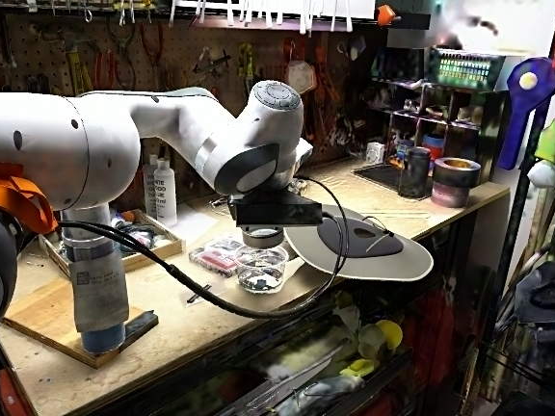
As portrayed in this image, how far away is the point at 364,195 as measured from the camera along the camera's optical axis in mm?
1470

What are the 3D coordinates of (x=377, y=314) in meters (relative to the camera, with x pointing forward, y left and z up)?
(1.196, -0.267, -0.284)

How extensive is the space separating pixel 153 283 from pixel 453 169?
35.56 inches

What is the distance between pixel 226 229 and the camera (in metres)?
1.218

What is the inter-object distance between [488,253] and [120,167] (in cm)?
161.8

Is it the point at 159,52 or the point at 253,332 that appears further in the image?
the point at 159,52

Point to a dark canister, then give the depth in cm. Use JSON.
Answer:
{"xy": [411, 160], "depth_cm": 140.5}

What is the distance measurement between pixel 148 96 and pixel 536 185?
857 millimetres

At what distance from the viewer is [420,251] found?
1.095 m

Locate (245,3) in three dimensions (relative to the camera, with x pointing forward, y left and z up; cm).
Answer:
(103.1, 7.3, 46.7)

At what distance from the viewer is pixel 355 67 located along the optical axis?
1751mm

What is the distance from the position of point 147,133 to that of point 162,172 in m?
0.556

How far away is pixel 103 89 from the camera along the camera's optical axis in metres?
1.140

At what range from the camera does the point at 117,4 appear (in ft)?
2.789

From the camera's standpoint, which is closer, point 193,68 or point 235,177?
point 235,177

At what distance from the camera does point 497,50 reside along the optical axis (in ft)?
5.008

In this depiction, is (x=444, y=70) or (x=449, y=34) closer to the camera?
(x=444, y=70)

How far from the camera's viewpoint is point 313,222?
2.407 feet

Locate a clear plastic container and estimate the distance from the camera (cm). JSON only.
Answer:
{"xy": [246, 262], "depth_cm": 100.2}
